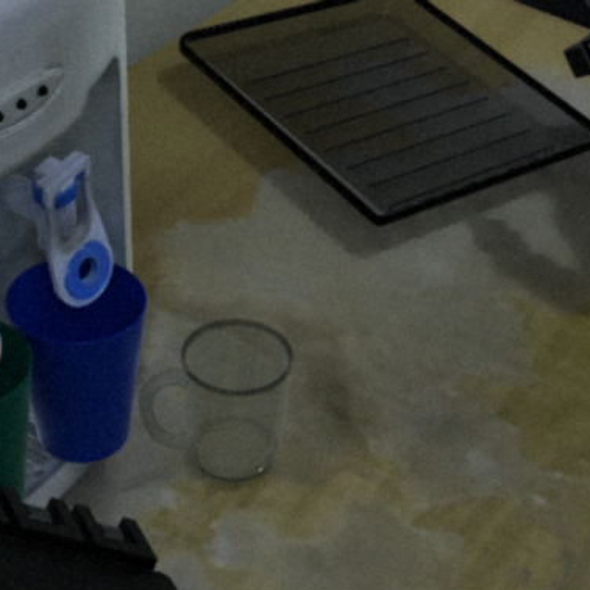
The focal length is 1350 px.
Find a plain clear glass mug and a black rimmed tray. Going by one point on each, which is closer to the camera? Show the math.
Plain clear glass mug: pixel (219, 380), depth: about 89.3 cm
Black rimmed tray: pixel (420, 81), depth: about 128.1 cm
Depths: 89.3 < 128.1
Closer: plain clear glass mug
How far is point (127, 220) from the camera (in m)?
0.84
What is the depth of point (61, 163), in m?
0.75
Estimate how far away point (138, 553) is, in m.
0.51
